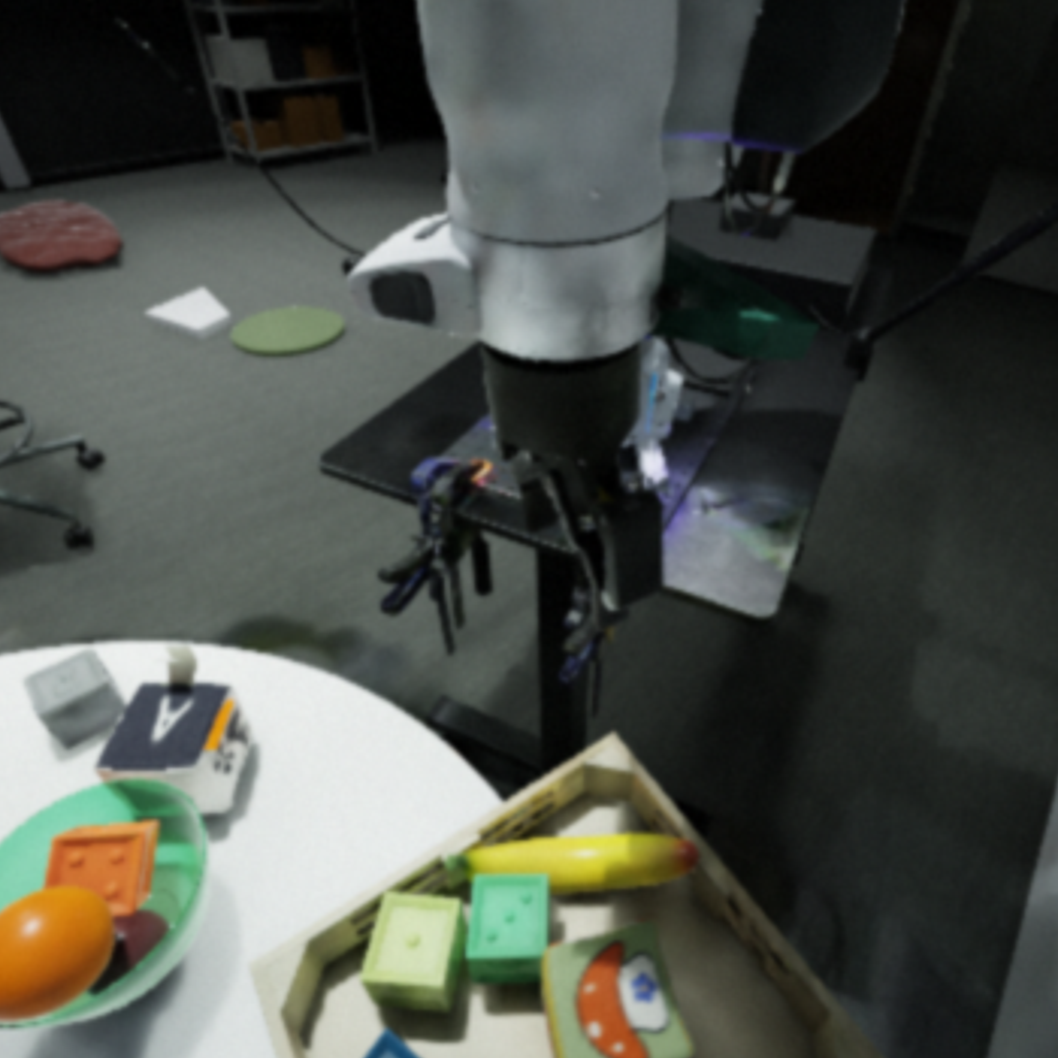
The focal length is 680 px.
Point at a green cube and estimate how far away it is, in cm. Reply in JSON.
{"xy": [497, 929], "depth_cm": 46.6}
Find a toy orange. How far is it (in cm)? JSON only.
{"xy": [40, 935], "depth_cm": 39.5}
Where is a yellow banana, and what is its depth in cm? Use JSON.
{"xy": [597, 860], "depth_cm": 51.7}
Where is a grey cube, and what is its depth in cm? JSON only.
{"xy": [80, 690], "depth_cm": 60.2}
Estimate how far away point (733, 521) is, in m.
0.817
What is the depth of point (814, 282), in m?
1.206
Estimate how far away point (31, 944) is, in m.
0.391
